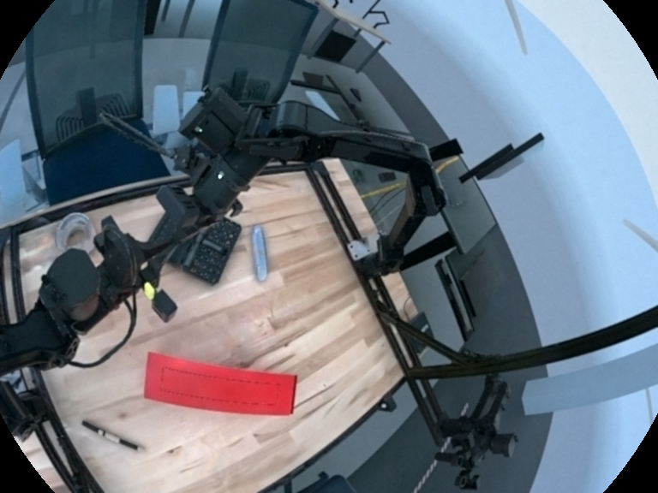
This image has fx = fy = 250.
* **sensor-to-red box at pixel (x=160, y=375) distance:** 12.0 in
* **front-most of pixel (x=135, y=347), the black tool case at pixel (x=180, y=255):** pixel (x=135, y=347)
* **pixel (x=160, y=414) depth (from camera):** 13.3 in
